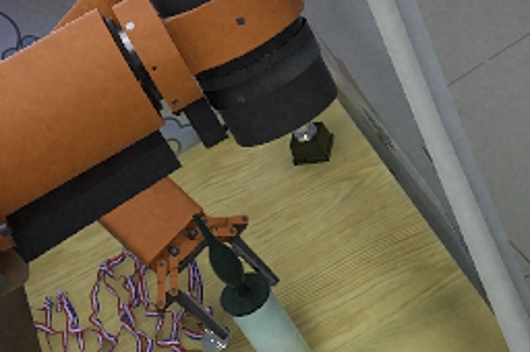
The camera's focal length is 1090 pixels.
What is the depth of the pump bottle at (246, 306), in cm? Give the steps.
Real span ~ 5.0 cm
Edge pixels: (231, 318), (271, 288)
Apparent span = sqrt((271 - 231)**2 + (318 - 288)**2) = 50 px
Depth = focal length * real span / apparent span = 1090 * 5.0 / 50 = 109.0 cm
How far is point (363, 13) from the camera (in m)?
0.674
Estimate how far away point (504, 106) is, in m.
2.509
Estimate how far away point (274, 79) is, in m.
0.650
